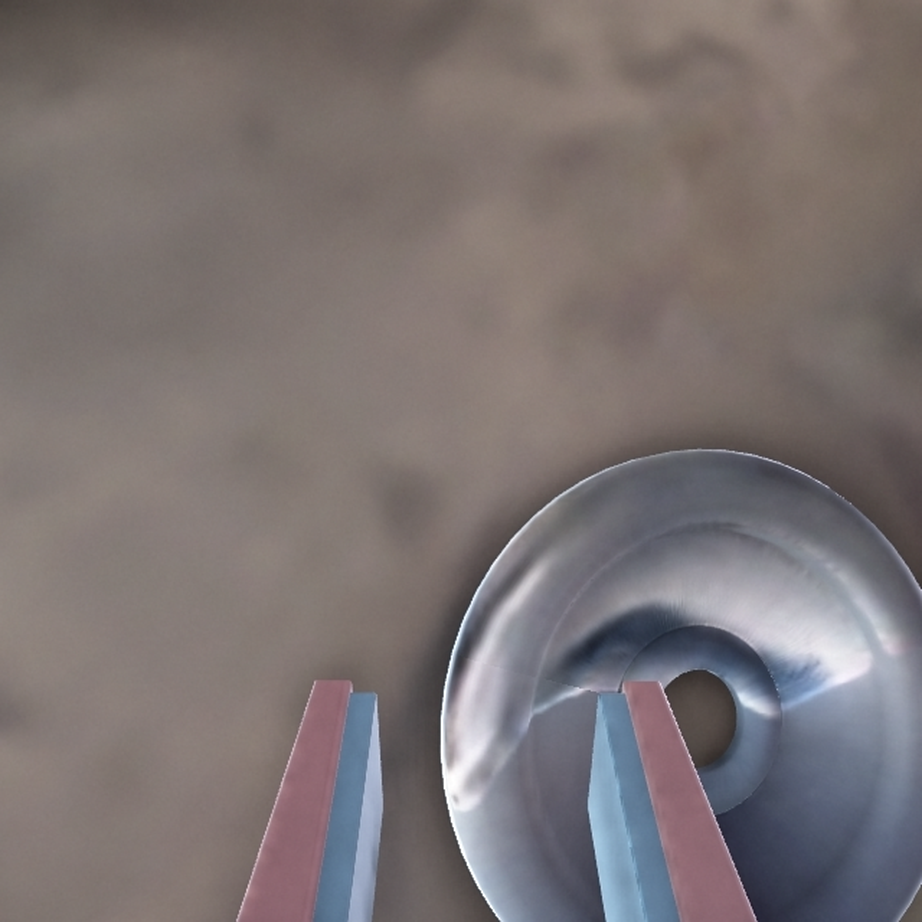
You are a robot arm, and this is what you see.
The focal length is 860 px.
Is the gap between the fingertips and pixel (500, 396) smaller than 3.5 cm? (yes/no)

no

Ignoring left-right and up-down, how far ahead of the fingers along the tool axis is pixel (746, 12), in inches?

4.0

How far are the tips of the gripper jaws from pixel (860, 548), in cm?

7.4

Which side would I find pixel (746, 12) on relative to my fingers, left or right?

right

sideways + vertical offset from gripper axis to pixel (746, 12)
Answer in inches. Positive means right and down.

(1.9, -3.1)

